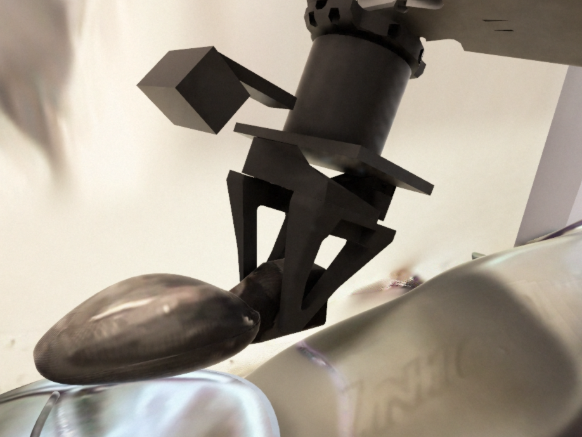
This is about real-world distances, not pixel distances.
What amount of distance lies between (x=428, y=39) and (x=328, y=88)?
0.222ft

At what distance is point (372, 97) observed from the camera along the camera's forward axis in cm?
20.3

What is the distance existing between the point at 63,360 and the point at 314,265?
0.137 m

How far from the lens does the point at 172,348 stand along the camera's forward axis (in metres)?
0.172

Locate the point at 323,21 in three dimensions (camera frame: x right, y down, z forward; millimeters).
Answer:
(16, -99, 204)

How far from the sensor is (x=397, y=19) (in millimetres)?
212

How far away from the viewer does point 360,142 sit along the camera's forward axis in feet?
0.673

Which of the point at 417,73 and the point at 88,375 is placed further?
the point at 417,73

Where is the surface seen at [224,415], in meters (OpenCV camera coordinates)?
(-0.064, 0.191, 0.388)

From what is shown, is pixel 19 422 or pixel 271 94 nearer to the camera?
pixel 271 94

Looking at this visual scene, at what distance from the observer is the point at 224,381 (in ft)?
1.395

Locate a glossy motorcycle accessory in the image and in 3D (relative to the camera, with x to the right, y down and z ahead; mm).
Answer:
[114, 347], at (-72, 52, 162)

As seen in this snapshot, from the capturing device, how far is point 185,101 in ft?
0.493

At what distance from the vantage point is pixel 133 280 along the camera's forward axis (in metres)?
0.190

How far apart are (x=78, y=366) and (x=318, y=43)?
0.617 ft

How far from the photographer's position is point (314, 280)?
23.1 centimetres

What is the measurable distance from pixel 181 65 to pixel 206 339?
11.7 centimetres

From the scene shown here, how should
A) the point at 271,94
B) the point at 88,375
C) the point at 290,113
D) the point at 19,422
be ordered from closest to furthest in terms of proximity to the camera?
1. the point at 88,375
2. the point at 271,94
3. the point at 290,113
4. the point at 19,422
